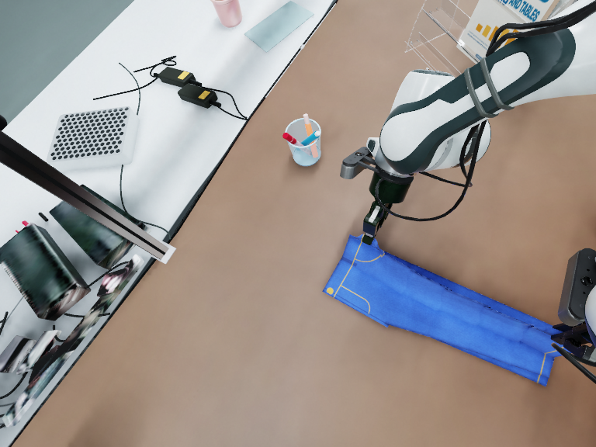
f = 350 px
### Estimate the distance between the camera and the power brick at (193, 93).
109.3 centimetres.

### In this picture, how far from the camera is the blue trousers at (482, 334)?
72.9 centimetres.

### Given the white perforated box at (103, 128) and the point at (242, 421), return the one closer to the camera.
The point at (242, 421).

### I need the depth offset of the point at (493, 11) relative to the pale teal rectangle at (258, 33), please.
-37.5 centimetres.

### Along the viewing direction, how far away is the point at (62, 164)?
104.0 centimetres.

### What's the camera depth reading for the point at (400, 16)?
114.9 centimetres.

